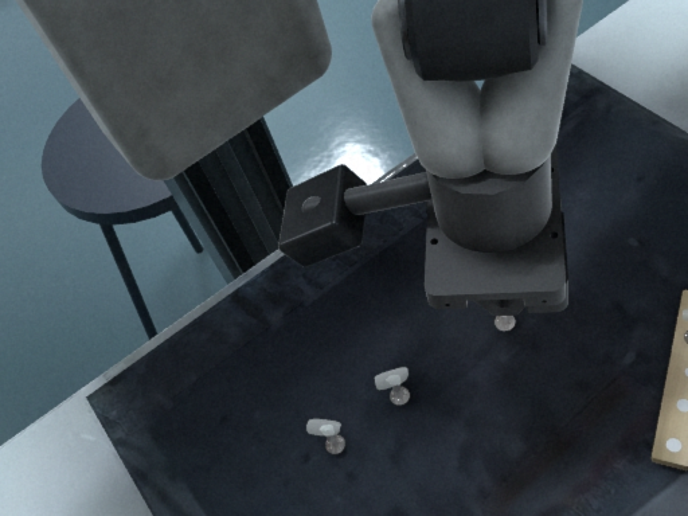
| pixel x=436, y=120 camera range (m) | 0.343 |
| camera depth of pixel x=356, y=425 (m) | 0.508 |
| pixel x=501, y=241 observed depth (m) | 0.379 |
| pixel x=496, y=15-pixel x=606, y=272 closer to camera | pixel x=496, y=15 |
